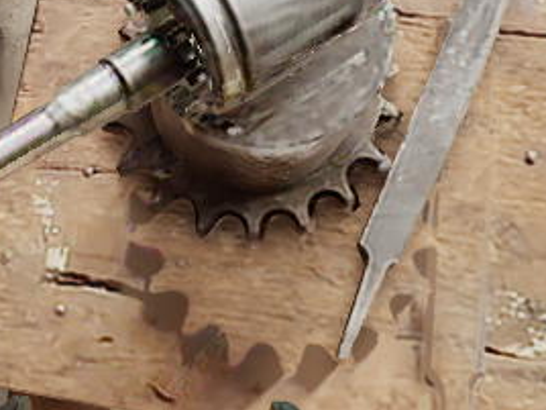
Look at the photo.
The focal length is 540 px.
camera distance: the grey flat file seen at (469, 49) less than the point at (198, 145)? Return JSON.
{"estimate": false}

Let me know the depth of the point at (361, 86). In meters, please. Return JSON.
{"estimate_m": 0.212}

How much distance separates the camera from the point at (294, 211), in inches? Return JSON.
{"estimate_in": 10.3}

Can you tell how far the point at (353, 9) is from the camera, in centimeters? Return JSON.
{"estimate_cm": 17.6}

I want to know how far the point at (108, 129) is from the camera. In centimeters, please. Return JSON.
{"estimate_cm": 26.2}

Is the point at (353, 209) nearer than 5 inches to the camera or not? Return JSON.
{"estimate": false}

